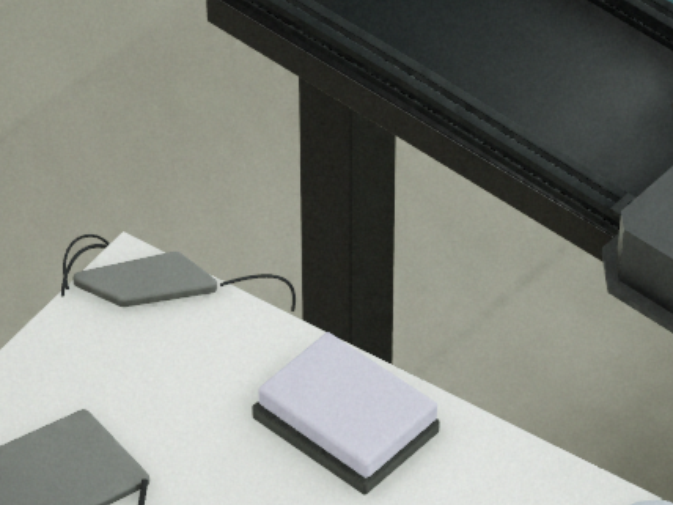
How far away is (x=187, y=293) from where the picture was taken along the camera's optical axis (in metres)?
2.064

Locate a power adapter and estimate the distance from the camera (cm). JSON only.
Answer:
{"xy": [139, 277], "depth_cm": 206.8}

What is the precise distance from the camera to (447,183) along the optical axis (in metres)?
3.137

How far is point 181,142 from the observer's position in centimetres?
317.5

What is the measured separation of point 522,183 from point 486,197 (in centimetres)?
100.7

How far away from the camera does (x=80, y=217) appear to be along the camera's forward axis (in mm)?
3107

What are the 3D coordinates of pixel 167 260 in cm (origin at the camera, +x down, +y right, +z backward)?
(0.5, -10.6, -207.8)

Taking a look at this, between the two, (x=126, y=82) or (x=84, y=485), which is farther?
(x=126, y=82)

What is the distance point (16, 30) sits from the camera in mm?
3283

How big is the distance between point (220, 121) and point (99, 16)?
0.638 ft

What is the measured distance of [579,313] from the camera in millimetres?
3023

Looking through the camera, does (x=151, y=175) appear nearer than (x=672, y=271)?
No

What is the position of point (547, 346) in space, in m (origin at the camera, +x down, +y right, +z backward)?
(0.086, 0.192, -2.995)

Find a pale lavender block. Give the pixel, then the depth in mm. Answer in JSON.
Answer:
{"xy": [367, 438], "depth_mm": 1957}

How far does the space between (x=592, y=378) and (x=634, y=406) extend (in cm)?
4.9

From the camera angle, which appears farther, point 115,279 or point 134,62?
point 134,62

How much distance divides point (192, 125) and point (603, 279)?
17.17 inches

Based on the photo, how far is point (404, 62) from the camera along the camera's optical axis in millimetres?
2165

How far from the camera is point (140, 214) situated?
3.110 meters
